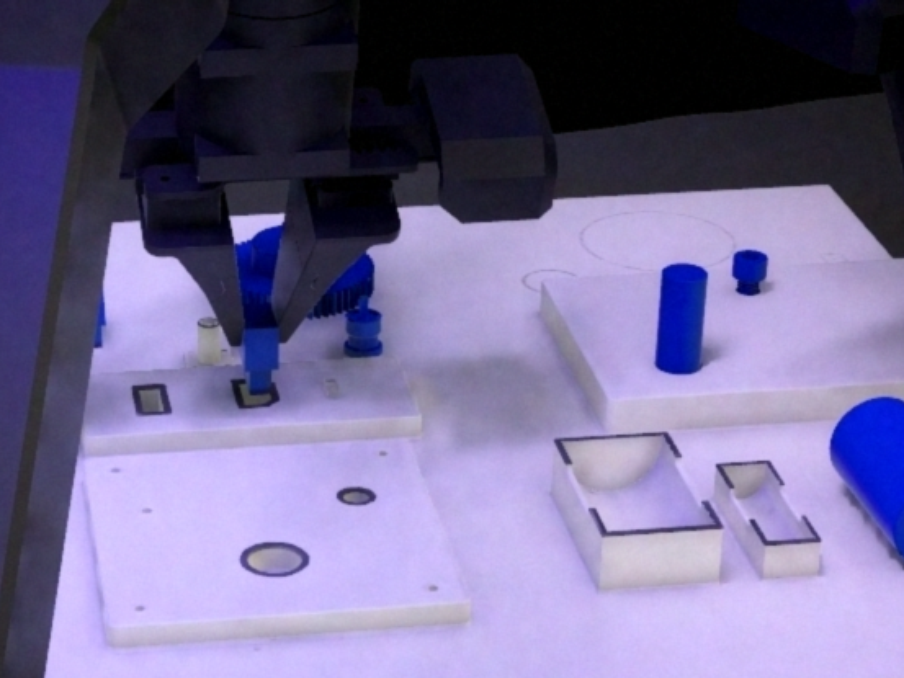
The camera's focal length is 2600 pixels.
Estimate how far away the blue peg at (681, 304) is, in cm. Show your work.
Physical span ≈ 3.9 cm
Endpoints: (677, 373), (685, 263)
Apparent span = sqrt((685 - 677)^2 + (373 - 263)^2) = 110 px
Distance from the camera = focal length * physical span / apparent span = 2600 * 3.9 / 110 = 92.2 cm
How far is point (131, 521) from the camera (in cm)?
83.4
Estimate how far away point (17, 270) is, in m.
0.446
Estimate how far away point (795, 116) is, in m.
1.203
